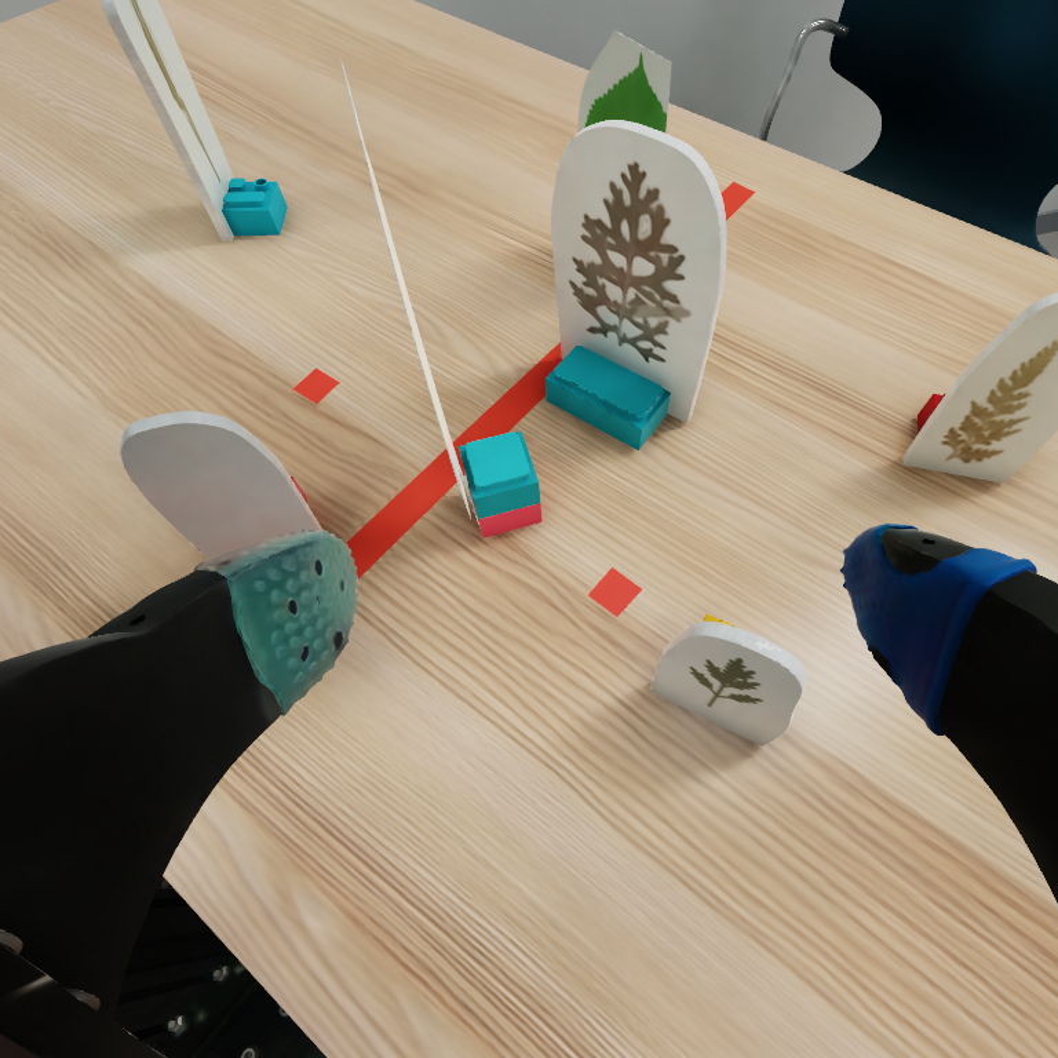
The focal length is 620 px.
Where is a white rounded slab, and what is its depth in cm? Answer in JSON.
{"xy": [234, 469], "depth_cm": 25.0}
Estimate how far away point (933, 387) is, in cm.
37.8
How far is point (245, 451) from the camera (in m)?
0.244
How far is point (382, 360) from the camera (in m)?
0.380
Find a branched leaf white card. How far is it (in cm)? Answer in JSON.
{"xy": [631, 312], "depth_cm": 31.6}
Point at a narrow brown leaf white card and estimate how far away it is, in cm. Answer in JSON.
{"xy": [171, 104], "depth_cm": 36.2}
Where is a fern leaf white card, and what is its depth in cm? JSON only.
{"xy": [1039, 346], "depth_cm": 27.4}
